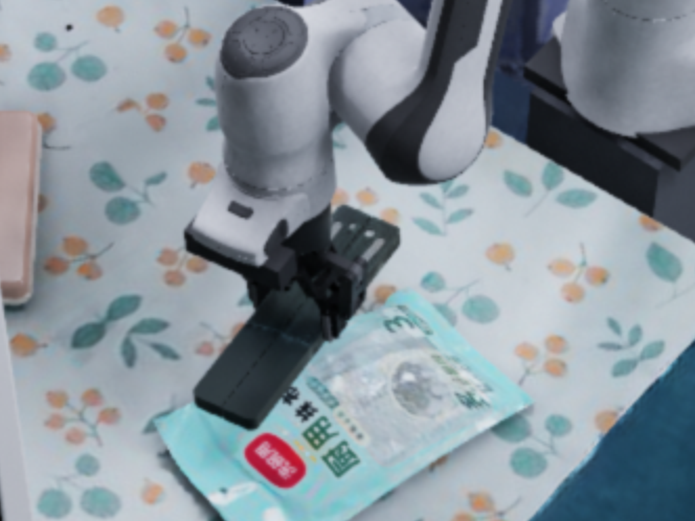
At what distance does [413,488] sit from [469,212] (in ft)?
0.960

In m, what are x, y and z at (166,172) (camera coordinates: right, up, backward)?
(-0.158, 0.077, -3.724)

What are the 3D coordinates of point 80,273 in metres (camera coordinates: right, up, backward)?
(-0.228, -0.011, -3.657)

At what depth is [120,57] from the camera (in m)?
3.800

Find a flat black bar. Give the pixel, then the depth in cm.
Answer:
(241, 373), 352.0 cm

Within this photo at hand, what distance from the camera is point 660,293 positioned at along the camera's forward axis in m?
3.657

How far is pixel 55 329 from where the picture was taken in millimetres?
3621

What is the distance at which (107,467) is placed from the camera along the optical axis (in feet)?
11.607

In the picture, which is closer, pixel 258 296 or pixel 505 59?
pixel 258 296

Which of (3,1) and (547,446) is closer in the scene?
(547,446)

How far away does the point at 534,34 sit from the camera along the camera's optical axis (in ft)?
12.965

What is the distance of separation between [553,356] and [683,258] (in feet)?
0.512

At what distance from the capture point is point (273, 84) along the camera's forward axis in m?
3.291

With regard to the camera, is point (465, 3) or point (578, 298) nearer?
point (465, 3)

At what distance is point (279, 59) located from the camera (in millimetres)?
3290

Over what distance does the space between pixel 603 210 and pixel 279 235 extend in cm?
42.3

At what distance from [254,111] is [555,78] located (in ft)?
1.764

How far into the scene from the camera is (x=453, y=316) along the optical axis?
11.935 ft
